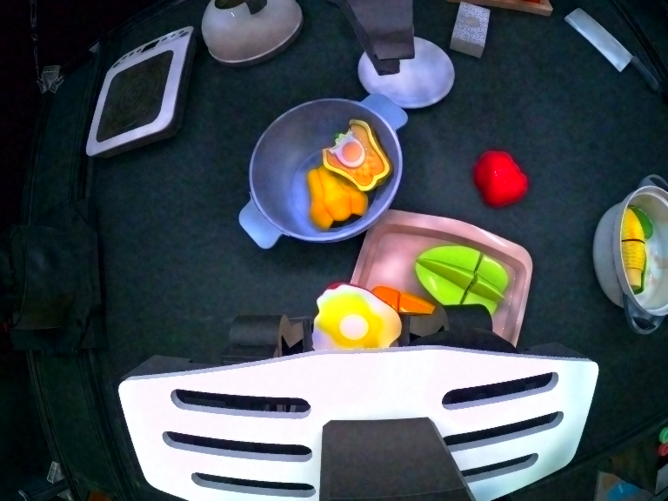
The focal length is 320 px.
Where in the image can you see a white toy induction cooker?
(162, 84)

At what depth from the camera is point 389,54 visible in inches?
4.20

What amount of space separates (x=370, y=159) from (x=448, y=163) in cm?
8.0

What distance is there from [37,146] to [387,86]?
609 millimetres

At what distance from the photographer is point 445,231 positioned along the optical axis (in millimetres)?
257

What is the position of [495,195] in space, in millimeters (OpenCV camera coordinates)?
(139, -48, 251)

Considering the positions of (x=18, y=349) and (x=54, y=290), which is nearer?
(x=54, y=290)

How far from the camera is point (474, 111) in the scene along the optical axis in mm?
279

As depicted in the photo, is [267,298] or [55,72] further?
[55,72]

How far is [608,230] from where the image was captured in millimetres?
213

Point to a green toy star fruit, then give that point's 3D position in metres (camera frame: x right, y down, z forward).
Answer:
(460, 262), at (0.097, 0.009, 0.233)

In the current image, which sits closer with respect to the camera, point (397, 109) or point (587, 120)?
point (397, 109)

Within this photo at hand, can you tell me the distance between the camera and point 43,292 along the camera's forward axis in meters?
0.249

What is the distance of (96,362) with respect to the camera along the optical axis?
315mm

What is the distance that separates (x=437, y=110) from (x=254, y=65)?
0.215 metres

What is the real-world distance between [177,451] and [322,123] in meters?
0.265

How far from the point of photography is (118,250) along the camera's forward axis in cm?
32.5

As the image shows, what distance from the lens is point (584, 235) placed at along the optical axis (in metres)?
0.246

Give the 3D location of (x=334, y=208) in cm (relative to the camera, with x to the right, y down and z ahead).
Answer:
(0.0, -3.3, 25.2)
